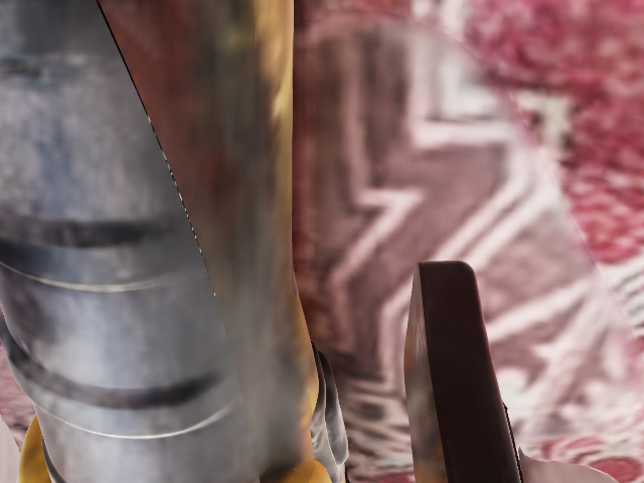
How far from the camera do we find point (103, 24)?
7.7cm

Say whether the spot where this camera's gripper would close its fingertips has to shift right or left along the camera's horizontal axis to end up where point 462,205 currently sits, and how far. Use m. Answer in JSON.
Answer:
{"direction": "right", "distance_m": 0.037}

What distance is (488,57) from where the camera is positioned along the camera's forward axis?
10.9 cm

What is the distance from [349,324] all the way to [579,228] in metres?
0.040

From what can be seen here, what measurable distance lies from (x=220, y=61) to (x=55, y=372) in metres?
0.051

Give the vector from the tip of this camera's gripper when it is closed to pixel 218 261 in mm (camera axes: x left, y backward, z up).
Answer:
(-5, 11, 3)

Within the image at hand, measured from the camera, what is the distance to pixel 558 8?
101 millimetres

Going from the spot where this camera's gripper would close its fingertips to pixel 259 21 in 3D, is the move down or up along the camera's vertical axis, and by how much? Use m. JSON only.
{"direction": "up", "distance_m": 0.028}

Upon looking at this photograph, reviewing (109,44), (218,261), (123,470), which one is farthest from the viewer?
(123,470)

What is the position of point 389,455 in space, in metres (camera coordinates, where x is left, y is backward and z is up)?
(-0.014, -0.182, -0.045)

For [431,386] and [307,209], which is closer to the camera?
[431,386]

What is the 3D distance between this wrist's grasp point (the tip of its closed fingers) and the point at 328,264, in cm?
2.7

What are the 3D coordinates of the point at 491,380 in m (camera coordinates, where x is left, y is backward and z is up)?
(-0.018, -0.090, -0.014)

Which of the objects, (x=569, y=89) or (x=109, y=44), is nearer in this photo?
(x=109, y=44)

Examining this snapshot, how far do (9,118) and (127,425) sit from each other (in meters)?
0.047

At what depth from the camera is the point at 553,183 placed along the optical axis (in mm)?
123

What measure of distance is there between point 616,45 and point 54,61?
63mm

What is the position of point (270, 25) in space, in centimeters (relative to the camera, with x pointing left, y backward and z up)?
(0.5, -9.1, 2.3)

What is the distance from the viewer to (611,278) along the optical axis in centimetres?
13.5

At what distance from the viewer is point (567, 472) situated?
86mm

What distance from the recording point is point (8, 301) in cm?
10.9

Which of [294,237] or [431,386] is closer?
[431,386]

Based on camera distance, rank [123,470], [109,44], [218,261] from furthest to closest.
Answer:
[123,470] > [218,261] > [109,44]

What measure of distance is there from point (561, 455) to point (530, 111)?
0.090 m

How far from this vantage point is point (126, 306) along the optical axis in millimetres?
101

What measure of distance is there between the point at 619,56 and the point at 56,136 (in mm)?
64

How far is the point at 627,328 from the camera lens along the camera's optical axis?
0.472 ft
